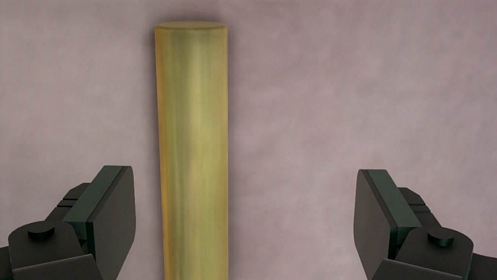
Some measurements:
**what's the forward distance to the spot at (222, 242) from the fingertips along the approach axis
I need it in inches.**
approximately 2.1 in

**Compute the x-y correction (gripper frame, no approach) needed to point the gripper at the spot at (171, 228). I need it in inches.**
1.1 in to the left, 1.3 in down

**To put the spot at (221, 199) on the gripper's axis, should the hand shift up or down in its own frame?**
down

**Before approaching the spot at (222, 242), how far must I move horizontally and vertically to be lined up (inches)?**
0.4 in to the left, 1.6 in down

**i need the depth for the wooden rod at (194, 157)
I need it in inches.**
approximately 8.0 in

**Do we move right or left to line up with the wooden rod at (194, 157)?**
left

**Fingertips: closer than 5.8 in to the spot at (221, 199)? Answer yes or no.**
yes

